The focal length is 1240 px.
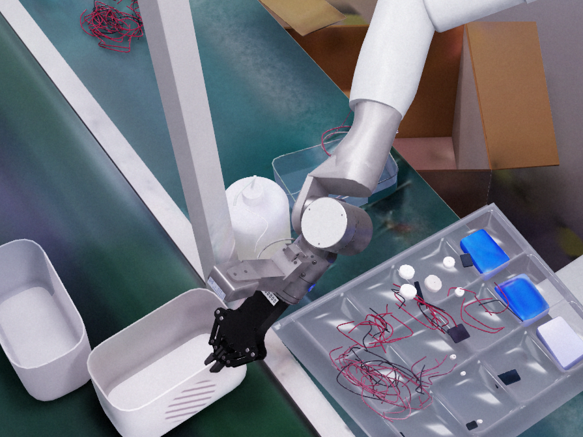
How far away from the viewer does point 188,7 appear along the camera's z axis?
4.361ft

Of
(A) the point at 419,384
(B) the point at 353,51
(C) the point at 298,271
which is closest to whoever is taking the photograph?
(C) the point at 298,271

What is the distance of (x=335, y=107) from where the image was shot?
206.3 centimetres

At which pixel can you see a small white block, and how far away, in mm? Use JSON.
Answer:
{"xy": [567, 350], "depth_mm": 1769}

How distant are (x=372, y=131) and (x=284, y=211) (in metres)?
0.20

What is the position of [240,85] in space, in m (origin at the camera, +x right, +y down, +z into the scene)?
(-0.086, -0.224, 2.096)

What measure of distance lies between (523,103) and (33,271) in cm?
112.0

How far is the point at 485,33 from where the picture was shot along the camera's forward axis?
2.61 m

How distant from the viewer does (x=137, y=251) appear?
191.8 cm

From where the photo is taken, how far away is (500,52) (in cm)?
258.5

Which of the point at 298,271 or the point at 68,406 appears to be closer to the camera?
the point at 298,271

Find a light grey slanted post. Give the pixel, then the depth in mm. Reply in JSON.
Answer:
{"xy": [180, 84], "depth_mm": 1396}

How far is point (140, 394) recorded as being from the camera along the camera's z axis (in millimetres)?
1765

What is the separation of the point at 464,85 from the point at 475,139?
0.545 ft

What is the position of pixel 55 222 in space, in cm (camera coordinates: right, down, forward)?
(-37.0, 0.6, 195.5)

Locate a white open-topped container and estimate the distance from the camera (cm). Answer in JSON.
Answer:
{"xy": [137, 373], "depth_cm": 178.4}

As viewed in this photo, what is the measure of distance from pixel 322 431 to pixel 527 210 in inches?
48.30

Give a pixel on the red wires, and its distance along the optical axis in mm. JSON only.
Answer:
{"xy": [122, 28], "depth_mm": 2151}

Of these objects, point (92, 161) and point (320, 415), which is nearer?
point (320, 415)

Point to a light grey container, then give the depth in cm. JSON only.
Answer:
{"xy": [49, 342], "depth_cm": 183.0}

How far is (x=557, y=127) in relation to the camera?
2943mm

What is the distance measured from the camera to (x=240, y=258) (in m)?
1.79
